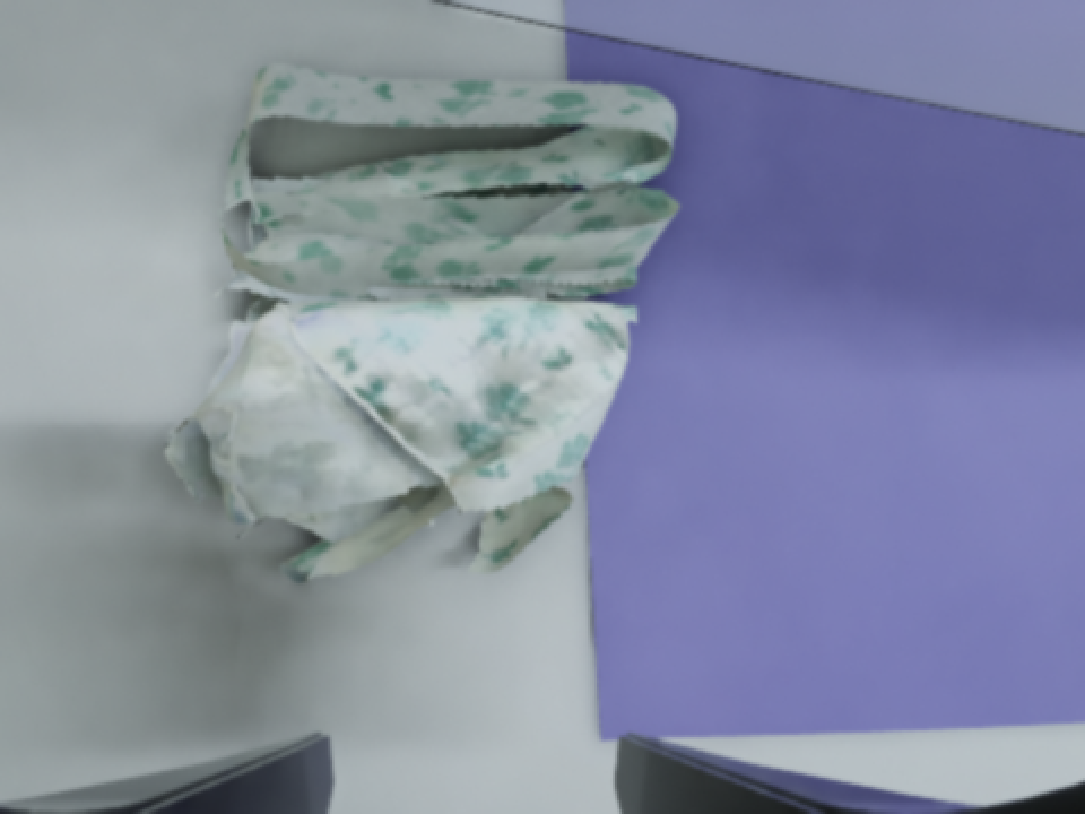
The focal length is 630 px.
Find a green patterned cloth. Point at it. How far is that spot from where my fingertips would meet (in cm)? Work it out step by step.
Where the fingertips would meet: pixel (474, 756), depth: about 10.8 cm
Green patterned cloth: pixel (446, 328), depth: about 19.4 cm
Ahead = object depth - fingertip depth = 19.4 - 10.8 = 8.6 cm
Right of the fingertips: about -0.8 cm
Down from the fingertips: about -8.4 cm
Distance = sqrt(ahead^2 + right^2 + down^2) = sqrt(8.6^2 + (-0.8)^2 + (-8.4)^2) = 12.0 cm
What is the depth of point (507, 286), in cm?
22.0
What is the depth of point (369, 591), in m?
0.263
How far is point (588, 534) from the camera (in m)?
0.259
